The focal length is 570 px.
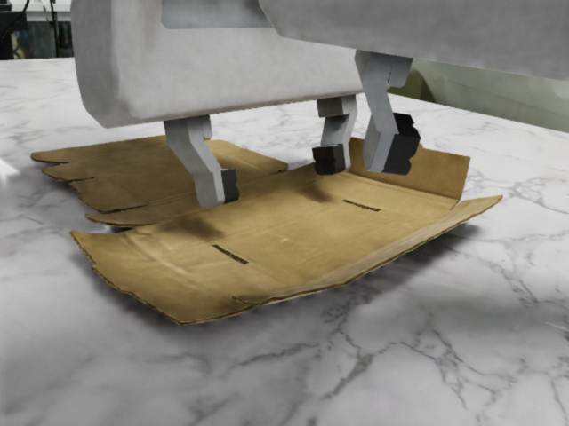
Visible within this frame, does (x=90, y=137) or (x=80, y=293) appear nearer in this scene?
(x=80, y=293)

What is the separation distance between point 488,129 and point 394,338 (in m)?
0.418

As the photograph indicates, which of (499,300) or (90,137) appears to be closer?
(499,300)

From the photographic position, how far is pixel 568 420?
0.630 feet

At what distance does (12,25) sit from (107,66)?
860 millimetres

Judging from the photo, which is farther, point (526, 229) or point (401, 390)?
point (526, 229)

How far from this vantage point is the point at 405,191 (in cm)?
36.9

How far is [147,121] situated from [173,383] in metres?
0.115

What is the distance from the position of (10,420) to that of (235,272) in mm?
115

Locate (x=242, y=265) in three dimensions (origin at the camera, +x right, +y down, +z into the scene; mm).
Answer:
(-20, 26, 276)

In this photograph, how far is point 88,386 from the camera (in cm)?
19.5

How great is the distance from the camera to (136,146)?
1.479 ft

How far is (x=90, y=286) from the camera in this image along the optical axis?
0.256 m

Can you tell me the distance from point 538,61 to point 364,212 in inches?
7.24

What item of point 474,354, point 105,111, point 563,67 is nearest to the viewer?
point 563,67

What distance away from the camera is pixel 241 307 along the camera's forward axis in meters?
0.235

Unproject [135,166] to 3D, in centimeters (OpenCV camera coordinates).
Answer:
(-10.6, -3.3, 40.3)

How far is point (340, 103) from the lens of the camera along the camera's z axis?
345 mm

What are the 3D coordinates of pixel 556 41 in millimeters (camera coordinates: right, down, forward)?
(80, -50, 166)

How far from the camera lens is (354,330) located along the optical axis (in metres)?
0.235

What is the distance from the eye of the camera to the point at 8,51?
101.0 centimetres

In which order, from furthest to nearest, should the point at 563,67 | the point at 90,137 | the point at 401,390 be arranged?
1. the point at 90,137
2. the point at 401,390
3. the point at 563,67

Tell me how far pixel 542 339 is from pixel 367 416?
0.094 metres
